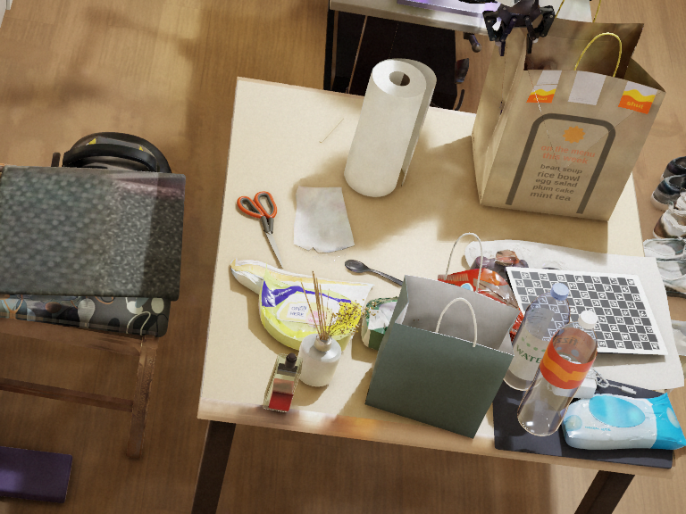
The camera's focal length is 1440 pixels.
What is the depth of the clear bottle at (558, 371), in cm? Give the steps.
Real size ≈ 8.1 cm
Edge pixels: (540, 362), (582, 383)
Size in the image = sqrt((582 - 540)^2 + (383 - 362)^2) = 47 px
Distance = focal length * real size / size in the image = 1440 * 8.1 / 47 = 248.2 cm
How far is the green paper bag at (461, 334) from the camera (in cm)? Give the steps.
Real size ≈ 23.3 cm
Edge pixels: (393, 310), (513, 352)
Size in the image = sqrt((513 - 393)^2 + (352 - 310)^2) = 127 px
Distance = focal length * real size / size in the image = 1440 * 23.3 / 127 = 264.2 cm
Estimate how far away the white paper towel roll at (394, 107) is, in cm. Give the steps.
Real size ≈ 29.9 cm
Edge pixels: (369, 196), (409, 58)
Size in the image = sqrt((409 - 369)^2 + (196 - 58)^2) = 144 px
Distance = focal length * real size / size in the image = 1440 * 29.9 / 144 = 299.0 cm
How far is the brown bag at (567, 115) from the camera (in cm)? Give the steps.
Real size ≈ 41.3 cm
Edge pixels: (543, 213), (591, 22)
Size in the image = sqrt((591 - 543)^2 + (213 - 22)^2) = 197 px
Distance = focal length * real size / size in the image = 1440 * 41.3 / 197 = 301.9 cm
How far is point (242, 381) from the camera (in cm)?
261.9
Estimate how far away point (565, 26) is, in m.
2.903
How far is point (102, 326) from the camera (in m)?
3.058
